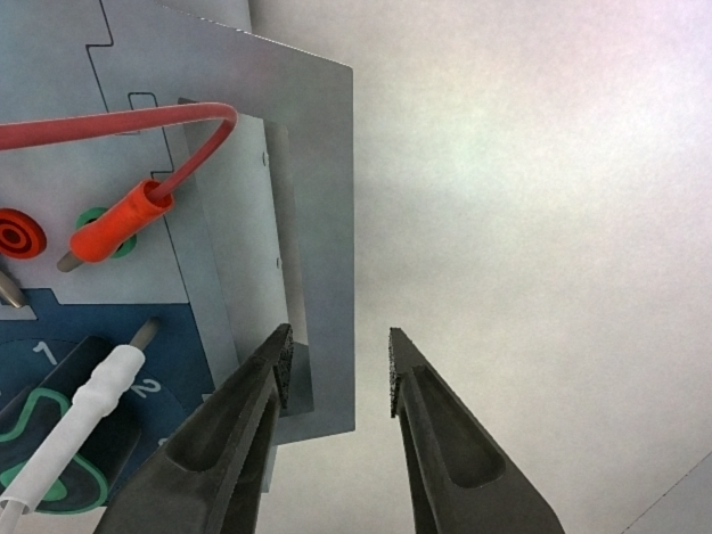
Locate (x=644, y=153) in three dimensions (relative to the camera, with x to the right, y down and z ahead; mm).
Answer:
(130, -51, 159)

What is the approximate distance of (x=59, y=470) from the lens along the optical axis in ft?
0.21

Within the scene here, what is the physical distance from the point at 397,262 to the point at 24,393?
15.3 cm

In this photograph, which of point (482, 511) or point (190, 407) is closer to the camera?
point (482, 511)

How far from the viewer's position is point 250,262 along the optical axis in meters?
0.12

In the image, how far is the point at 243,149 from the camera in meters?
0.12

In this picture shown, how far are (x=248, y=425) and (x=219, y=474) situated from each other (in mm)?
14

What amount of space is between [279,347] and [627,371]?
0.24 meters

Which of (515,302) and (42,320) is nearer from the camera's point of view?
(42,320)

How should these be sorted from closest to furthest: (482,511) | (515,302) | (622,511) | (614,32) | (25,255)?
(482,511)
(25,255)
(614,32)
(515,302)
(622,511)

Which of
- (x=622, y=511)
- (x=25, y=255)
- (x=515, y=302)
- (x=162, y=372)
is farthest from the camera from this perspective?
(x=622, y=511)

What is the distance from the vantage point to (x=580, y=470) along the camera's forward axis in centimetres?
28.4

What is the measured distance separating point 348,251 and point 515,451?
0.26 m

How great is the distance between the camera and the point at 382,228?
0.577ft

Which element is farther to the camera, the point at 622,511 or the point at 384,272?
the point at 622,511

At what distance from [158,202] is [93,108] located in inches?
0.95

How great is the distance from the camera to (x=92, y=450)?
0.344 feet

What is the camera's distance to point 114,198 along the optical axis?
0.276 ft

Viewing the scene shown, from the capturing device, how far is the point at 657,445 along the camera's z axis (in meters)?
0.27

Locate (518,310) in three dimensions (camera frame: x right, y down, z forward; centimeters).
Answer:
(9.4, 2.5, 20.2)

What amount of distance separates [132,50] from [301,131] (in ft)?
0.12

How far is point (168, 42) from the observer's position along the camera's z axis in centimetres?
6.9

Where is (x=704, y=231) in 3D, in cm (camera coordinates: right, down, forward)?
(17.6, -1.8, 17.9)
